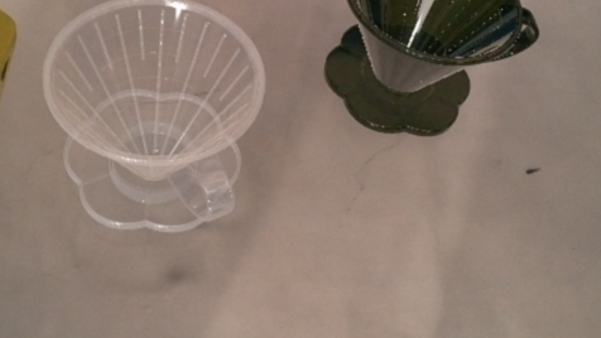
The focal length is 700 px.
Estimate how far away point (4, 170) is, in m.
0.393
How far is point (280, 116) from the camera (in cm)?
44.5
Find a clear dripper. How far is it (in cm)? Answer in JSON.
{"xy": [120, 48], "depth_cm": 37.5}
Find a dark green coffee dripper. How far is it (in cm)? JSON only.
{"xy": [414, 4], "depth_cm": 45.6}
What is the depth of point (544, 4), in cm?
55.4
